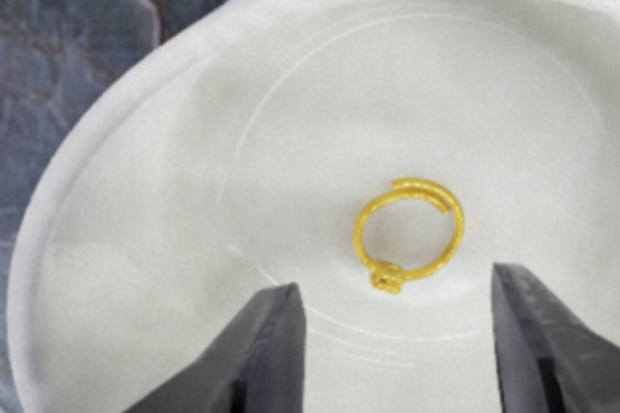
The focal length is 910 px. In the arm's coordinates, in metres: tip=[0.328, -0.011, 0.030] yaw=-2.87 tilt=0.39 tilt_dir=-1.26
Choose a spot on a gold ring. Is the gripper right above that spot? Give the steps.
Gold ring: at (394, 274)
Spot straight below the gripper: (384, 167)
Offset right in the picture ≈ 0.000 m
Offset up in the picture ≈ -0.022 m
Picture right, in the arm's axes = (cos(yaw), sin(yaw)) = (cos(-2.87), sin(-2.87)) = (-0.963, -0.268)
Picture up, in the arm's axes = (-sin(yaw), cos(yaw)) = (0.268, -0.963)
Move = offset right × picture right + offset up × picture up = 0.000 × (-0.963, -0.268) + (-0.022) × (0.268, -0.963) = (-0.006, 0.021) m
New position = tip + move = (0.328, -0.011) + (-0.006, 0.021) = (0.322, 0.010) m
Distance to move = √((-0.006)² + 0.021²) = 0.022 m
Lined up (within 0.02 m)? 0.022 ≥ 0.02, so no
